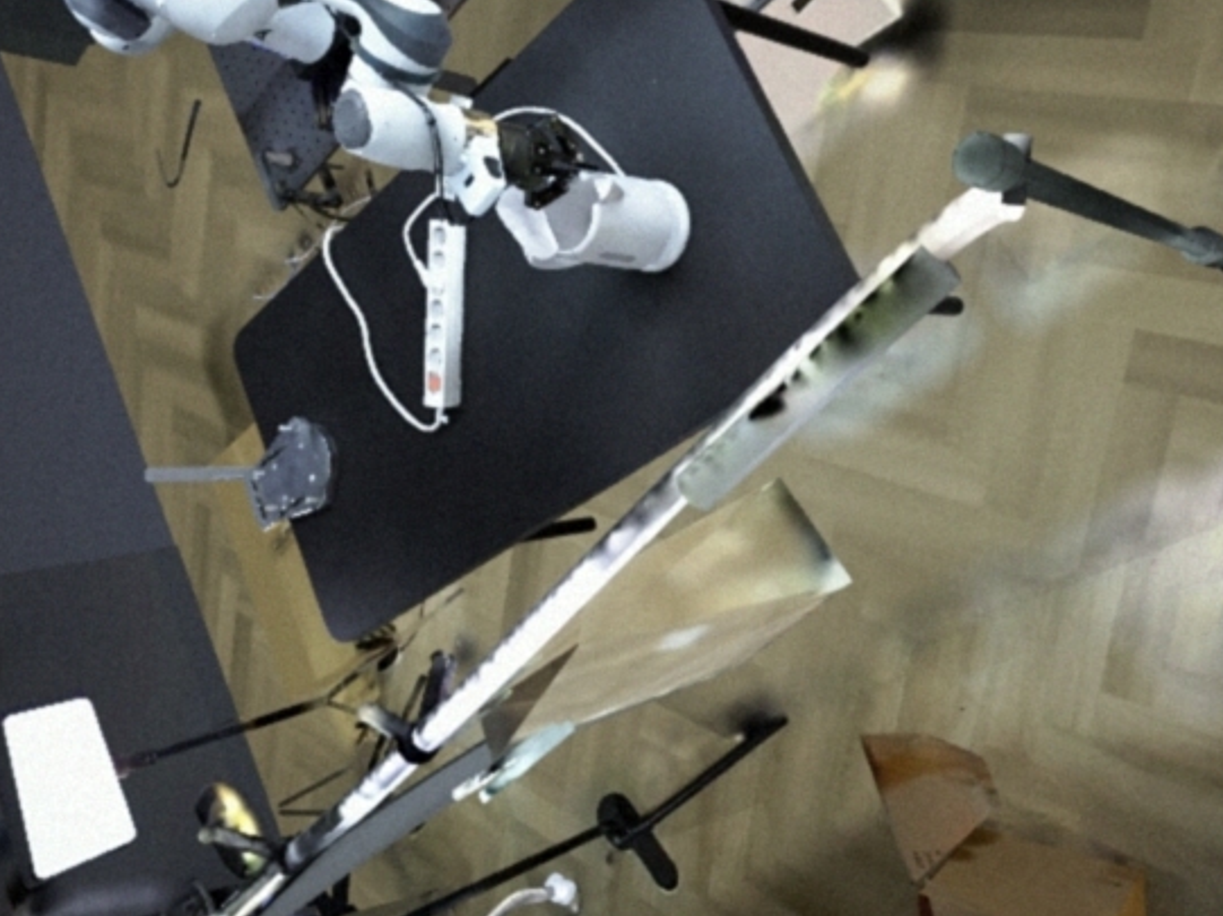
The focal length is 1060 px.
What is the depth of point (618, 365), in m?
1.653
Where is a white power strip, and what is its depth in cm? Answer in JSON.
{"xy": [444, 396], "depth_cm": 182.5}
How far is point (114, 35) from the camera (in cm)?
136.5
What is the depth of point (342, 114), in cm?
121.9
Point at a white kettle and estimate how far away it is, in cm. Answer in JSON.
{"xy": [609, 202], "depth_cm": 143.0}
